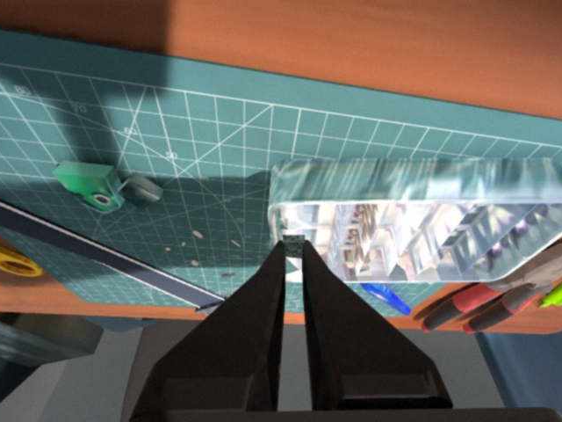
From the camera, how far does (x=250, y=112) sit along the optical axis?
0.305ft

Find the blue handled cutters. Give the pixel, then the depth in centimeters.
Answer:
(386, 297), 18.8 centimeters

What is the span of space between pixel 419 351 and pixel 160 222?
13.7 centimetres

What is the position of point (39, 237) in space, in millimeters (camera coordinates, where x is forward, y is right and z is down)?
(157, -139, 15)

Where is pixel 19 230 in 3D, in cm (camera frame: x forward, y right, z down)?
(15.2, -14.5, 1.1)

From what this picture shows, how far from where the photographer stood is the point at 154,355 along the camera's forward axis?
0.68 m

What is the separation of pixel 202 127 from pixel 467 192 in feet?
0.34

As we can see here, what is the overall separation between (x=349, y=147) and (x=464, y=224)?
8.3 centimetres

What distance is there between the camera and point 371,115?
0.09 meters

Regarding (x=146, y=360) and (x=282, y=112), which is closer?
(x=282, y=112)

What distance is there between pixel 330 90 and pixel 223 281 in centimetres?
16.3

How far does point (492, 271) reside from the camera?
13.8 cm

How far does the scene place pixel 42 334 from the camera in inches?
25.19

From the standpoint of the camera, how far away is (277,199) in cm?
9.5

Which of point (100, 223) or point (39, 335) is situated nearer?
point (100, 223)

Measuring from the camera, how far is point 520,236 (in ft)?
0.40

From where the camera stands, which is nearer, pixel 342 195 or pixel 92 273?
pixel 342 195

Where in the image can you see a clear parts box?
(487,212)

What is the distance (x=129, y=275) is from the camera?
19.1 cm
